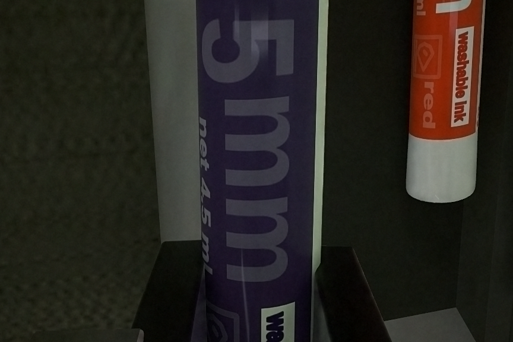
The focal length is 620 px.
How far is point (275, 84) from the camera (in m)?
0.074
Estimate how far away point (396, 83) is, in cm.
15.8
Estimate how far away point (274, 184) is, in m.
0.077
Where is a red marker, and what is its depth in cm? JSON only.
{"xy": [454, 83], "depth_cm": 14.0}
